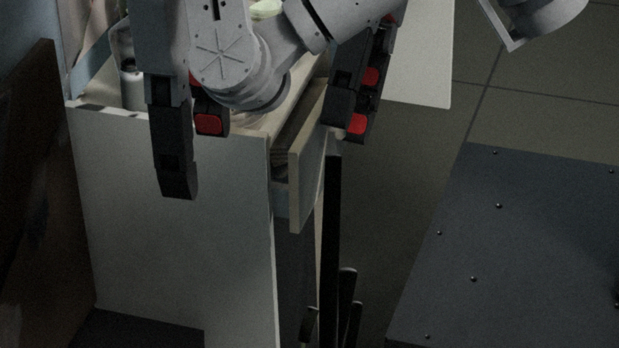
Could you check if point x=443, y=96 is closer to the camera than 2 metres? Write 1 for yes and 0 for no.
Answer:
0
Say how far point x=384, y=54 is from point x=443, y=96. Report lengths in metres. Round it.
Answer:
That's roughly 1.2 metres.
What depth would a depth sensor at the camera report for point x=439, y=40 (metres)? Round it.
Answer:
Approximately 3.2 metres.
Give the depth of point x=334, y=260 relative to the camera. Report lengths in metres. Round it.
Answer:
I'd estimate 1.9 metres.
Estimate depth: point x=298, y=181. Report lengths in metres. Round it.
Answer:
Close to 2.0 metres.
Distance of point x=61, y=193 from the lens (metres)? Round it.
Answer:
Approximately 2.0 metres.
